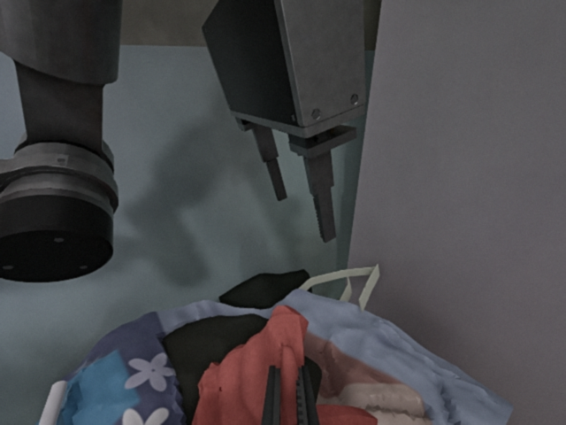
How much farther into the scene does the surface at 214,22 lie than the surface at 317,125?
4.6 centimetres
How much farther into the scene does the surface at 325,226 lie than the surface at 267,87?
6.1 centimetres
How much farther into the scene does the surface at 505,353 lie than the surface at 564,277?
6.1 centimetres
